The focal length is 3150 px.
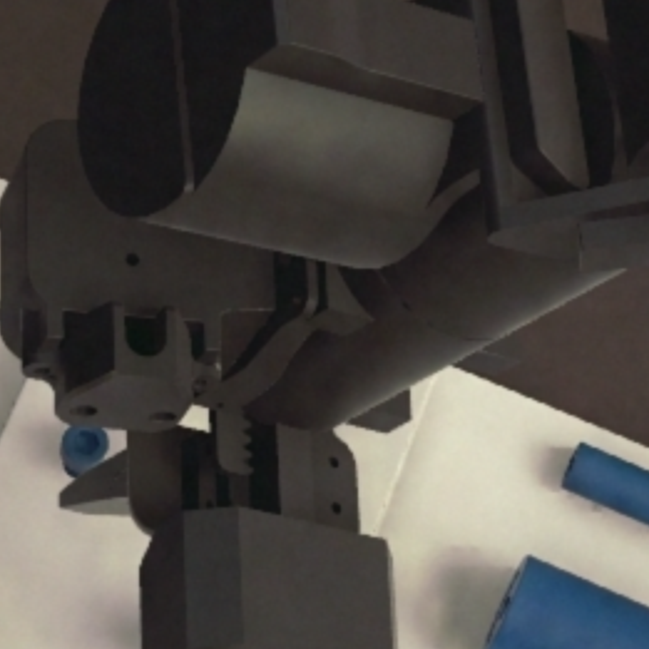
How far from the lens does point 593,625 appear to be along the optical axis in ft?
2.797

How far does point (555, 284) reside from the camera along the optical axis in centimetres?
68.2

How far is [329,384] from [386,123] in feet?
0.353

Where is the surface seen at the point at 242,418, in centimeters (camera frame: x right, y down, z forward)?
(-2.0, 2.2, 74.9)

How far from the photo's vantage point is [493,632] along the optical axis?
2.857 feet

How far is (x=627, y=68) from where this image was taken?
25.02 inches

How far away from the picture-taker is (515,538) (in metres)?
0.894

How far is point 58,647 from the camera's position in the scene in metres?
0.842

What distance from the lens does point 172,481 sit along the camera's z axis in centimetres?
75.3

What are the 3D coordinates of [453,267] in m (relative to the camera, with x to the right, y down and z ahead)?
(0.028, -0.012, 0.684)

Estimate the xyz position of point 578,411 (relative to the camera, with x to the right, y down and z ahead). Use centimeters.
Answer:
(7.4, 2.6, 92.1)

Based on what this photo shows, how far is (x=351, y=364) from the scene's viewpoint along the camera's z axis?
0.719m

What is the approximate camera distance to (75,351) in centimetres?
69.1

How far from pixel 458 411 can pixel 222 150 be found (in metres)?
0.302
